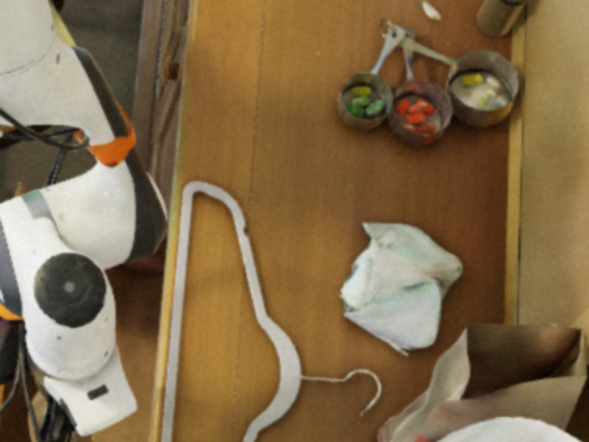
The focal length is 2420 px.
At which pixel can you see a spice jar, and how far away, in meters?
(492, 24), 2.874 meters

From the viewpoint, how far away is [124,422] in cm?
287.4

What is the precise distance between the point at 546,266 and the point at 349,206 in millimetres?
255

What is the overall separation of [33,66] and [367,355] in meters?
0.69

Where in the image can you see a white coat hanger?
[288, 360]

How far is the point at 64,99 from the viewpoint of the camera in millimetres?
2215

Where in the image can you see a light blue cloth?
(391, 267)

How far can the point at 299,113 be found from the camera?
280.6 cm

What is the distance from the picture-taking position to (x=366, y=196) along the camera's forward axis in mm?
2780

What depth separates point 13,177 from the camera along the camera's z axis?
3.66 m

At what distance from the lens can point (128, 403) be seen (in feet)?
7.84

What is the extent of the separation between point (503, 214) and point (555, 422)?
0.40 metres

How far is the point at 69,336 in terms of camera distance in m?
2.28

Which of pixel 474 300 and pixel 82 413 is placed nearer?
pixel 82 413

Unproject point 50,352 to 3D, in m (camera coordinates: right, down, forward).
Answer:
(-0.233, 0.126, 2.313)

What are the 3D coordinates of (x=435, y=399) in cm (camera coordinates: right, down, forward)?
(14.6, 18.5, 251.6)

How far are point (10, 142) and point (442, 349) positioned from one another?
0.59 m

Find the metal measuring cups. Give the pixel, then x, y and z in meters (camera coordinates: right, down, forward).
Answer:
(497, 61), at (0.239, -0.188, 2.850)

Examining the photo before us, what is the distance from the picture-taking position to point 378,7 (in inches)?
113.57

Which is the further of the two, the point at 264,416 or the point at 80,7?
the point at 80,7
